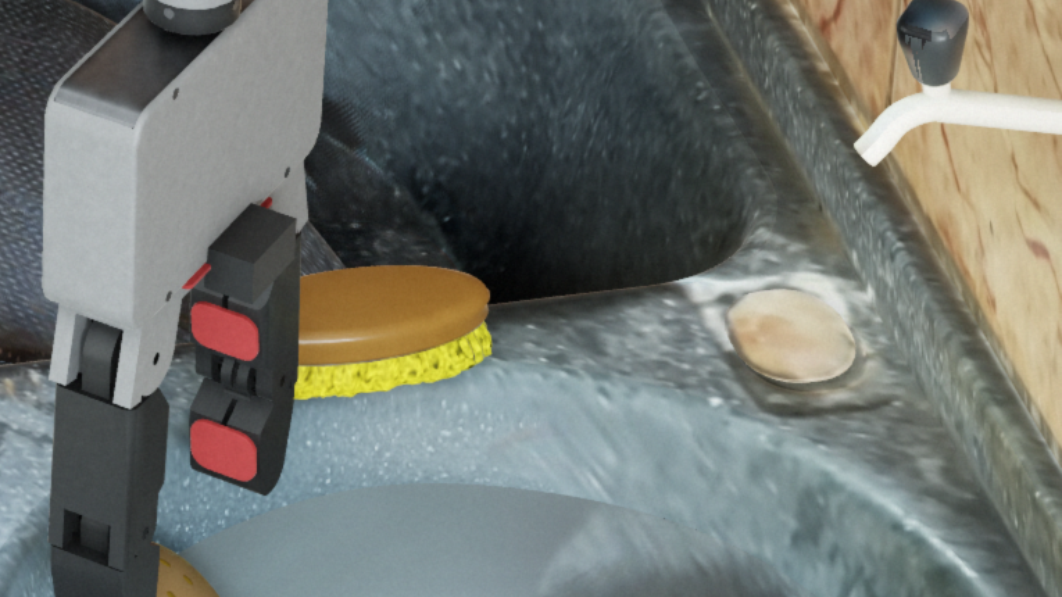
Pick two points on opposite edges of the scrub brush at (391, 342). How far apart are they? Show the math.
Actual span ~ 6.2 cm
Opposite edges: (387, 265), (394, 387)
Span in the image = sqrt((394 - 387)**2 + (387 - 265)**2) = 122 px
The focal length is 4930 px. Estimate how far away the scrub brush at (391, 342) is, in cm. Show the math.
Depth = focal length * actual span / span in the image = 4930 * 6.2 / 122 = 250.5 cm
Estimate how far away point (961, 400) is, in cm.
238.8
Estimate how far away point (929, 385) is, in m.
2.428
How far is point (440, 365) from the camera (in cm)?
241.5
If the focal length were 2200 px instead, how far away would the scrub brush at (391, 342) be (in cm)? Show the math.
Depth = focal length * actual span / span in the image = 2200 * 6.2 / 122 = 111.8 cm
